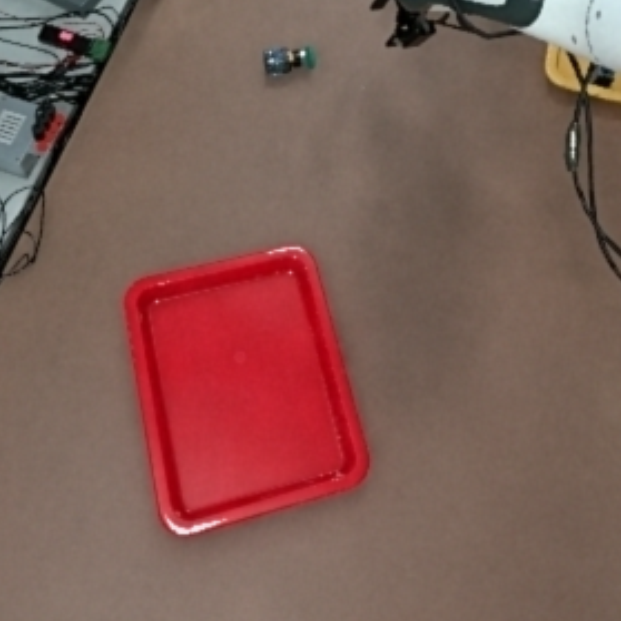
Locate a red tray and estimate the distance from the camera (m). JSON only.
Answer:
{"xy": [223, 388], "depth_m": 1.161}

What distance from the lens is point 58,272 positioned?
1197mm

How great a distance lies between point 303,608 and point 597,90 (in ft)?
2.860

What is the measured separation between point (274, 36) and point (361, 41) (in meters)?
0.143

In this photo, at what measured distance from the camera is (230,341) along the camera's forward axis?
1.180m

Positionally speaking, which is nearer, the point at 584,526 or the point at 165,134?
the point at 584,526

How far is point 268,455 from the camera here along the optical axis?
1140 mm

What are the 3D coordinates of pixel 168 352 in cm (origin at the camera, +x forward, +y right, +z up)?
(117.0, -18.7, -5.0)

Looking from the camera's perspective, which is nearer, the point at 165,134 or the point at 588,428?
the point at 588,428

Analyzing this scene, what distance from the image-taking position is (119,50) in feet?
4.306

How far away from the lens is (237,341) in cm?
118.1

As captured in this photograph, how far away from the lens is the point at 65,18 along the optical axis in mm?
1333

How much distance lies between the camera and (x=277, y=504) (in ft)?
3.590

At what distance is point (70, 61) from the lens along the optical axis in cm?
127.5

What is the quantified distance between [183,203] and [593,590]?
29.30 inches

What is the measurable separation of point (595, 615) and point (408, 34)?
31.41 inches

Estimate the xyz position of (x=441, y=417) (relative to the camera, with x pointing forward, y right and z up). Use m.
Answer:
(1.171, 0.177, -0.138)
